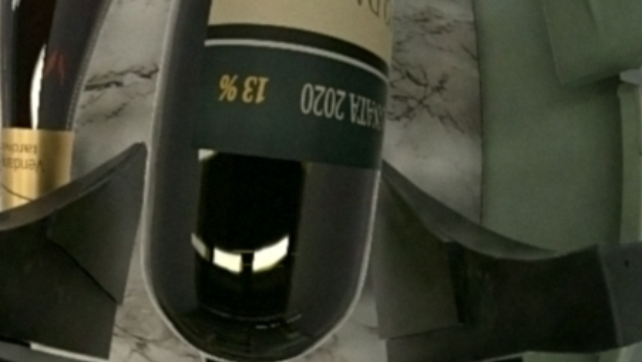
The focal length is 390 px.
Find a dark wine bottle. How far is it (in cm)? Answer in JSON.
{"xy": [292, 10], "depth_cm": 8.9}
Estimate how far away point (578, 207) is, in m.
0.092
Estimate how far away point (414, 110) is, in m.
0.170
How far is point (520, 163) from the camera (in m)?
0.130
